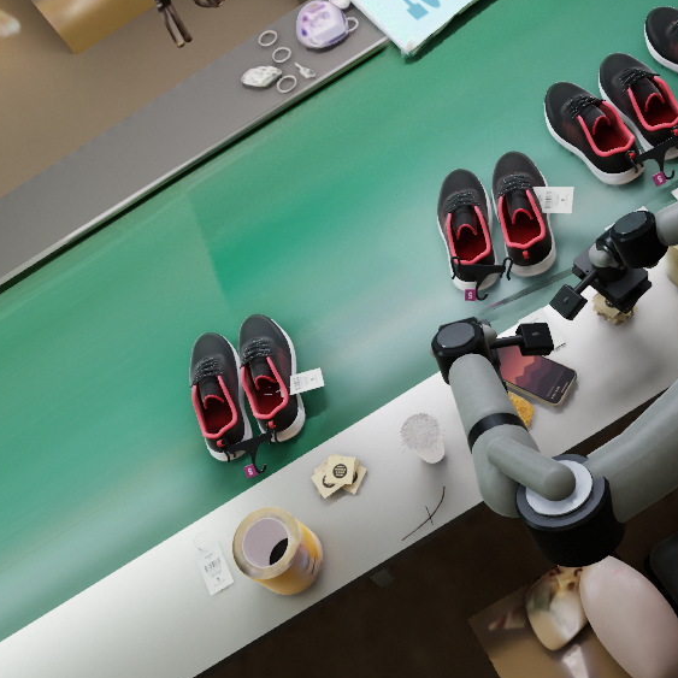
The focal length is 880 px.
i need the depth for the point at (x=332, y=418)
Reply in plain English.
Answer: The z-distance from the camera to the point at (x=332, y=418) is 1.59 m.
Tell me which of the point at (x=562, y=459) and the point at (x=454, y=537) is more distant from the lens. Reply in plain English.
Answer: Between the point at (x=562, y=459) and the point at (x=454, y=537), the greater distance from the camera belongs to the point at (x=454, y=537).
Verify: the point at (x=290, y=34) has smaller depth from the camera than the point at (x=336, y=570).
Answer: no
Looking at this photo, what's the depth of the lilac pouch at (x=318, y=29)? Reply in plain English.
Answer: The lilac pouch at (x=318, y=29) sits 2.00 m from the camera.
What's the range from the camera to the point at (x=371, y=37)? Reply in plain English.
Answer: The point at (x=371, y=37) has a depth from the camera of 1.98 m.
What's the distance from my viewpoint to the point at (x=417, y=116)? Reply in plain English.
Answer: From where the picture was taken, the point at (x=417, y=116) is about 1.86 m away.
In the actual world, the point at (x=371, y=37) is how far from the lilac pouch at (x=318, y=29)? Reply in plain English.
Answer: distance from the point at (x=371, y=37) to the lilac pouch at (x=318, y=29) is roughly 0.12 m
